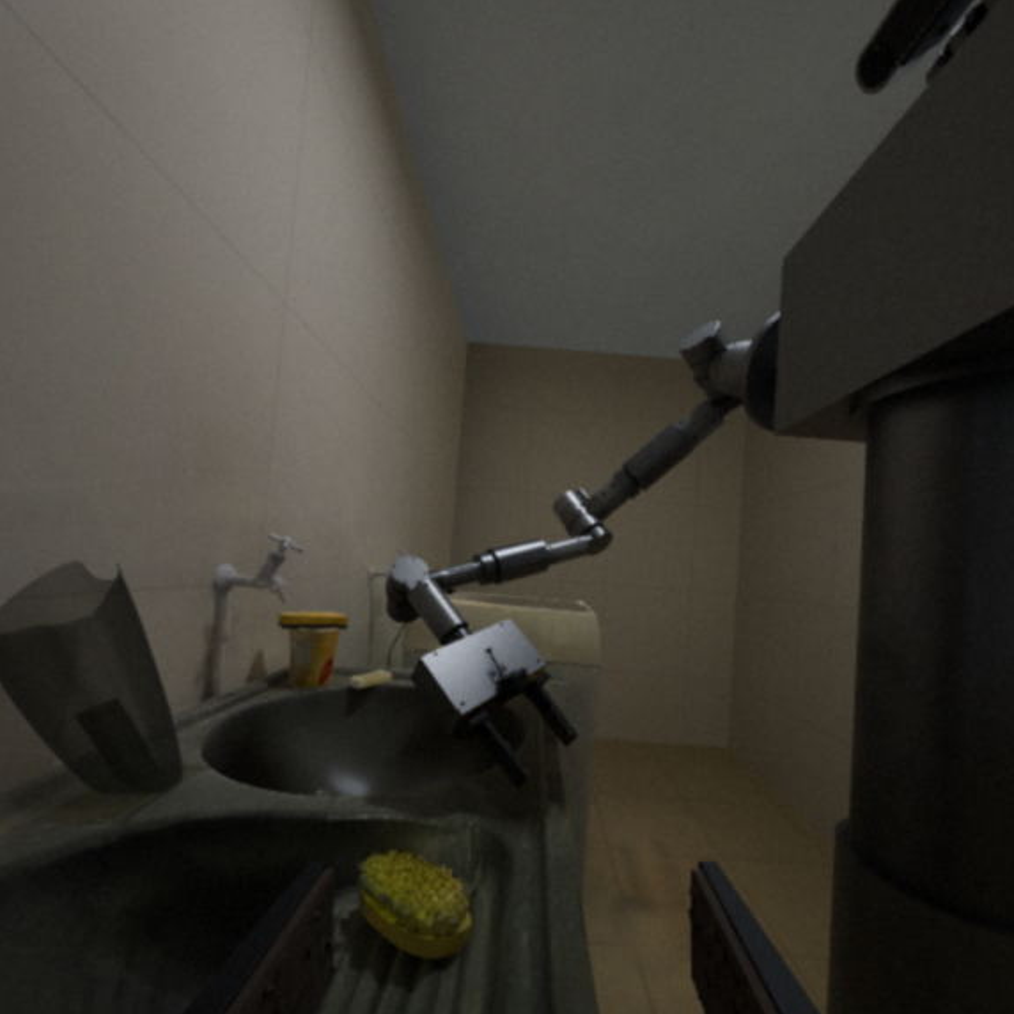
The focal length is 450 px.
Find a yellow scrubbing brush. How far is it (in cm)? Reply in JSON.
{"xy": [399, 903], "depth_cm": 36.2}
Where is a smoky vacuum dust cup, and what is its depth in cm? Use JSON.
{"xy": [101, 724], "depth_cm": 45.7}
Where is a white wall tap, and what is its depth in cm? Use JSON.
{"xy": [227, 573], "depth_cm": 78.9}
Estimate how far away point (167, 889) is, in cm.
43.2
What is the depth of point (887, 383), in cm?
37.6
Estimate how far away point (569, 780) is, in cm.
128.7
